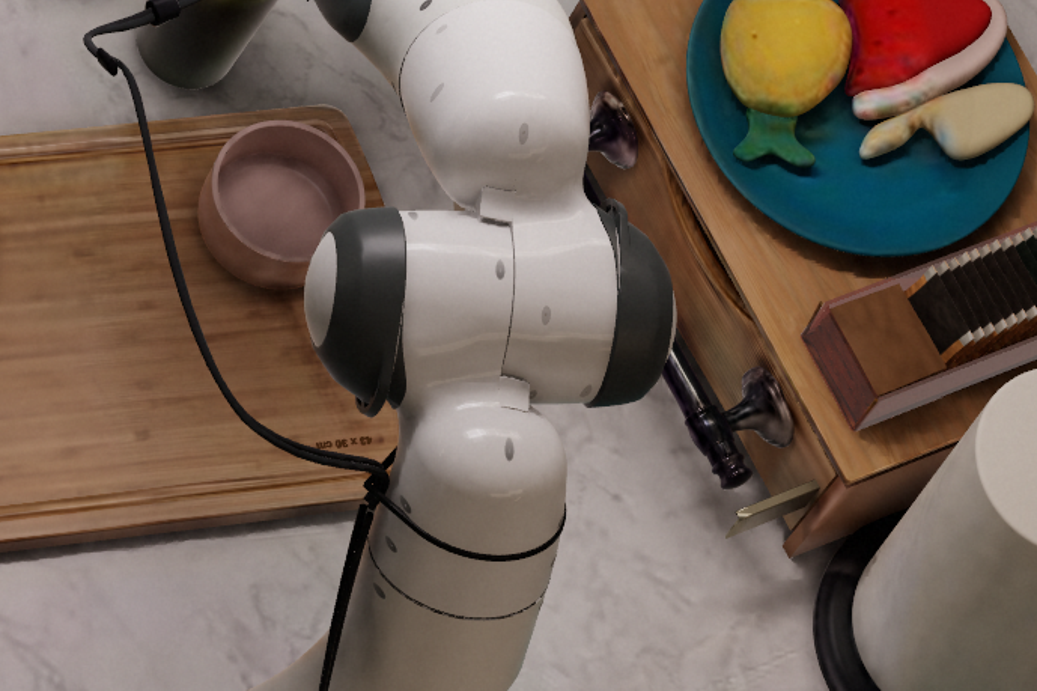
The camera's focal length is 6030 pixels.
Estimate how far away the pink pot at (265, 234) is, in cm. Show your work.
True size ≈ 11.8 cm
Edges: (224, 267), (326, 134)
Size in pixels = √((326 - 224)² + (267 - 134)²) = 168 px
Depth = focal length · true size / size in pixels = 6030 · 11.8 / 168 = 423.5 cm
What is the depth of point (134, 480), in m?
4.087
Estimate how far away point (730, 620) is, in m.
4.173
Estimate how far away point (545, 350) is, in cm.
349.4
